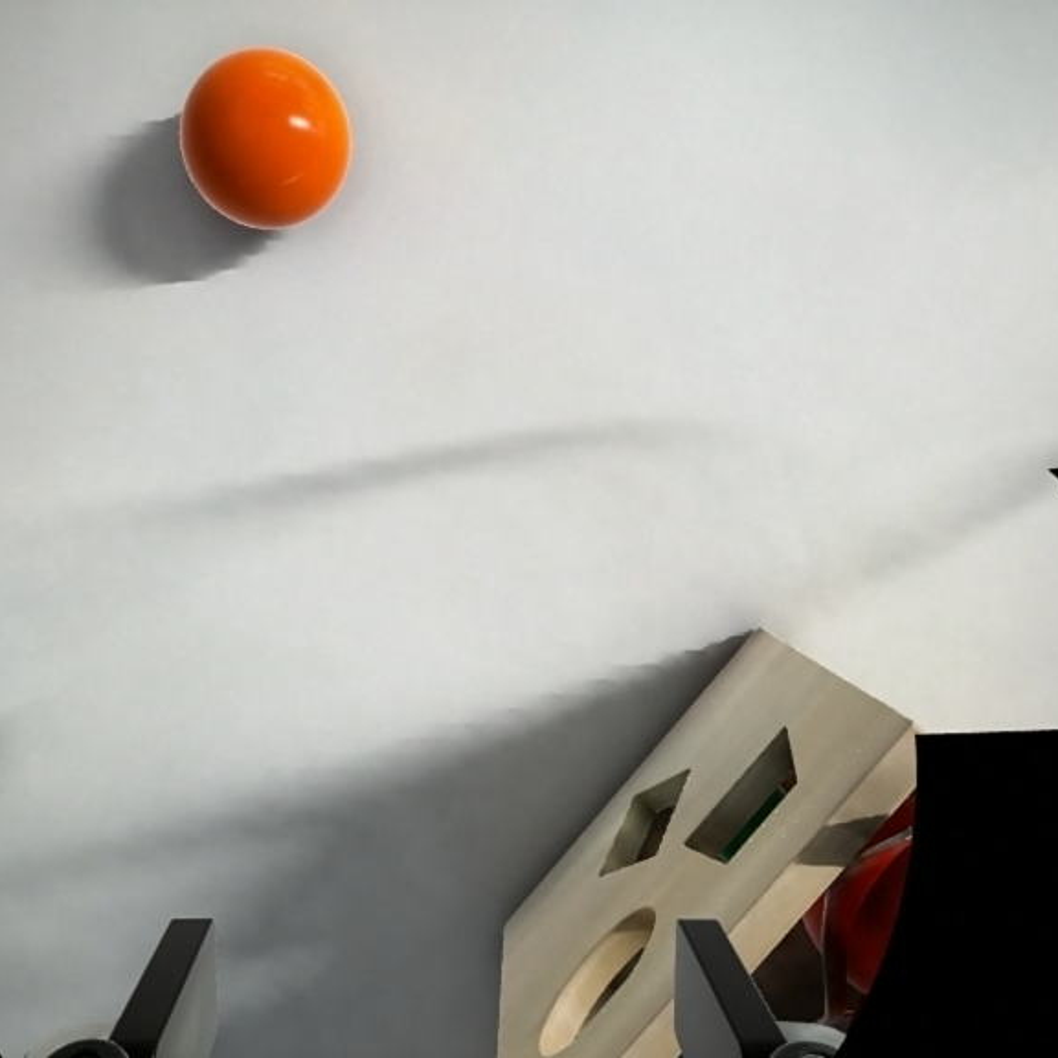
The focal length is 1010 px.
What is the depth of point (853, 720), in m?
0.232
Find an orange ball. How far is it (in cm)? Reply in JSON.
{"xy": [265, 168], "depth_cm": 29.5}
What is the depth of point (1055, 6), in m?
0.327
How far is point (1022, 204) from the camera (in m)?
0.332
